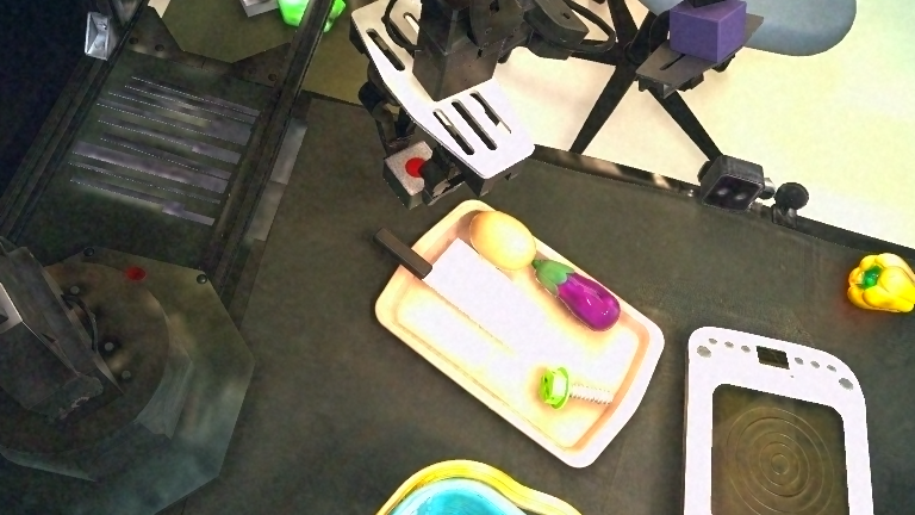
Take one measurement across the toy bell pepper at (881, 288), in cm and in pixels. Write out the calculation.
Actual size ≈ 3.6 cm
Endpoints: (881, 270), (881, 309)
Size in pixels = 309 - 270 = 39 px
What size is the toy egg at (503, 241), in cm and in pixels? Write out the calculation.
Actual size ≈ 6.2 cm
Endpoints: (476, 214), (527, 265)
Size in pixels = √((527 - 476)² + (265 - 214)²) = 72 px
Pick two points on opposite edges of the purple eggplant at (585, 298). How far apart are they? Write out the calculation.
Actual size ≈ 8.2 cm
Endpoints: (541, 261), (615, 324)
Size in pixels = √((615 - 541)² + (324 - 261)²) = 97 px
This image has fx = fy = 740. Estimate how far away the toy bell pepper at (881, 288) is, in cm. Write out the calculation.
Depth = focal length × actual size / size in pixels = 740 × 3.6 / 39 = 68.3 cm
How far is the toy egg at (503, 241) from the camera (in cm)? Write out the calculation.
Depth = focal length × actual size / size in pixels = 740 × 6.2 / 72 = 63.7 cm
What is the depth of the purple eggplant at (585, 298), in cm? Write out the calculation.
Depth = focal length × actual size / size in pixels = 740 × 8.2 / 97 = 62.6 cm
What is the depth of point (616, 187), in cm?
70.7
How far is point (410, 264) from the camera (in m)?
0.614
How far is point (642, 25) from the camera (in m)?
1.541
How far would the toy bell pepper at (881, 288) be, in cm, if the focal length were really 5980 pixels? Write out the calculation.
Depth = focal length × actual size / size in pixels = 5980 × 3.6 / 39 = 552.0 cm
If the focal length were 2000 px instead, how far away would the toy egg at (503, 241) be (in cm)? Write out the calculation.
Depth = focal length × actual size / size in pixels = 2000 × 6.2 / 72 = 172.2 cm
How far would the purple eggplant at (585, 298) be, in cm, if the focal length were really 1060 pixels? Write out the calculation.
Depth = focal length × actual size / size in pixels = 1060 × 8.2 / 97 = 89.6 cm
